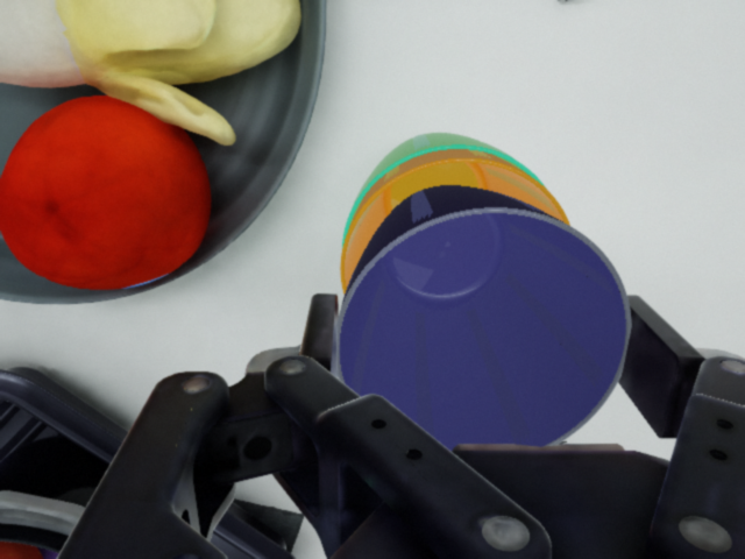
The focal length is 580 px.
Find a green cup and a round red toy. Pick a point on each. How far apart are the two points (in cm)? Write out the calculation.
Green cup: pixel (433, 139), depth ≈ 20.7 cm
Round red toy: pixel (107, 227), depth ≈ 20.3 cm
Gap across the image ≈ 11.9 cm
Depth gap = 20.7 - 20.3 = 0.4 cm
Distance = √(gap across the image² + depth gap²) = √(11.9² + 0.4²) = 11.9 cm
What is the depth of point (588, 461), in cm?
9.7
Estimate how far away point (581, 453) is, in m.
0.099
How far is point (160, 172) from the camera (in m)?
0.212
